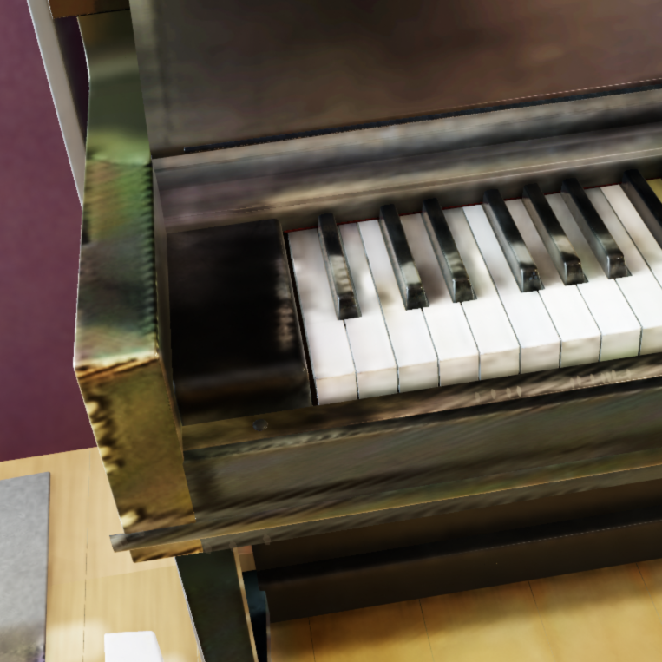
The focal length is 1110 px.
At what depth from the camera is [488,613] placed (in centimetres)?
136.9

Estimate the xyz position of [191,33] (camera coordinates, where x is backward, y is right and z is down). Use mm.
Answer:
(-684, -87, -185)

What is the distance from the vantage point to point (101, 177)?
682 millimetres

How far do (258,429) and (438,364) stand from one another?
0.11m

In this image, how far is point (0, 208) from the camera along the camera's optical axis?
132.7 centimetres

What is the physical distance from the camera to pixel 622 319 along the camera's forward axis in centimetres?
63.6

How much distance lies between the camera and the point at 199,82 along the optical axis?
26.86 inches

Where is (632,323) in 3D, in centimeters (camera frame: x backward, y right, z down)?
(-63.3, 17.2, -0.5)

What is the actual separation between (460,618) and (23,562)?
1.873ft

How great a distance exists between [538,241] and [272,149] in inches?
7.02

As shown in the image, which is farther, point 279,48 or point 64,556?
point 64,556

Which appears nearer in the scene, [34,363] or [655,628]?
[655,628]

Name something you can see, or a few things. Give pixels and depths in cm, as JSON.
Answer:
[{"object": "white key", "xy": [329, 377], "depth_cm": 62.0}]

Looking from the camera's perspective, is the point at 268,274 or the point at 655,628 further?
the point at 655,628

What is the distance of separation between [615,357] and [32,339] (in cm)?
99.7

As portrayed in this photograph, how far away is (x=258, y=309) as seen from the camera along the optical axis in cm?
65.4

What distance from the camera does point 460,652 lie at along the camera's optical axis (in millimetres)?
1334

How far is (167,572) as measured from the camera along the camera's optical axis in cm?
144.9
